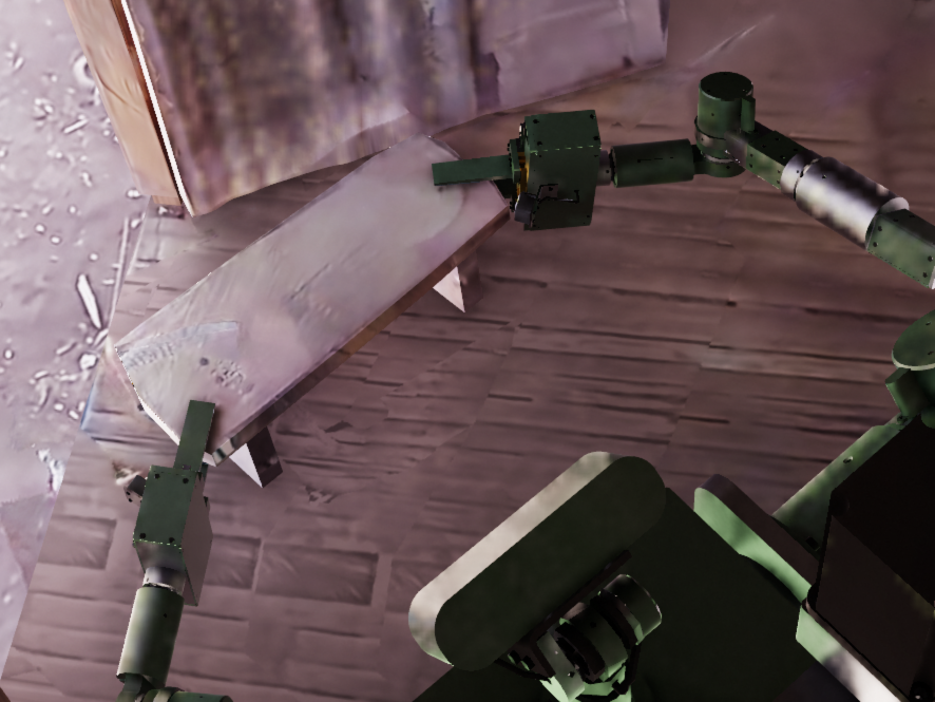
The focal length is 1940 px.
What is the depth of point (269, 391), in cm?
182.4
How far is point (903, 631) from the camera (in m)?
0.64
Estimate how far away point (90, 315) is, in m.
2.73
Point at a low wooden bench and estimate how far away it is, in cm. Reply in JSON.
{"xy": [311, 262], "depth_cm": 189.8}
